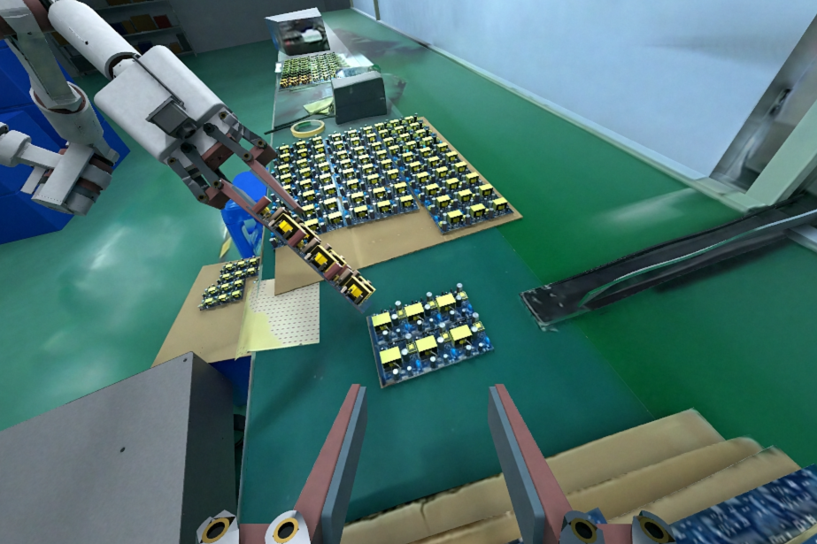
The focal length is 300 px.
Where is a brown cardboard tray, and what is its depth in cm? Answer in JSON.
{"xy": [418, 225], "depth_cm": 51.8}
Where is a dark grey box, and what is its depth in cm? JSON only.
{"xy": [353, 100], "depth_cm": 85.7}
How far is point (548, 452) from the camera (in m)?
0.274
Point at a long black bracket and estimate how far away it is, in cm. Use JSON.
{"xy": [699, 249], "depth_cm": 42.0}
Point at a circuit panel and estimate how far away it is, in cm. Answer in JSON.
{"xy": [431, 349], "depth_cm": 33.9}
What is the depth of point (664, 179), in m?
0.555
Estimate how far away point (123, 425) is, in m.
0.666
